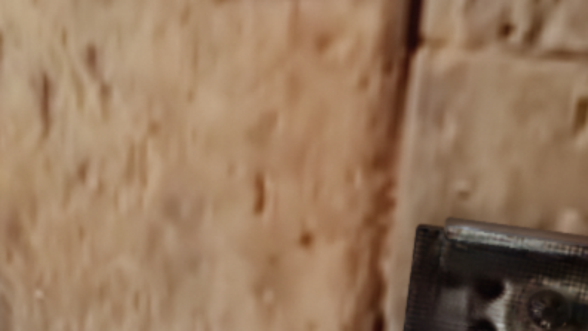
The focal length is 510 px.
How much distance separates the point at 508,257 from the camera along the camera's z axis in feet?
0.338

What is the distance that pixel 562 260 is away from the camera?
0.100 m

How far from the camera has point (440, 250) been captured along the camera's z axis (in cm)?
10.8

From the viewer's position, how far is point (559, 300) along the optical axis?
99 millimetres

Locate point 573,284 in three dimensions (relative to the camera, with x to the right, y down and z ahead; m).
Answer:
(0.057, 0.024, 0.100)

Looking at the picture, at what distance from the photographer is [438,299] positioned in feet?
0.355

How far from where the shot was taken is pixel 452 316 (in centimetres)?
10.8

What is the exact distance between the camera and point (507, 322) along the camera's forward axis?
0.105 meters

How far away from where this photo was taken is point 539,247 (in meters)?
0.098

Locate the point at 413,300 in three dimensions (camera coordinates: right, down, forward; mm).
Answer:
(27, 30, 111)

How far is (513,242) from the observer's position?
0.099 metres
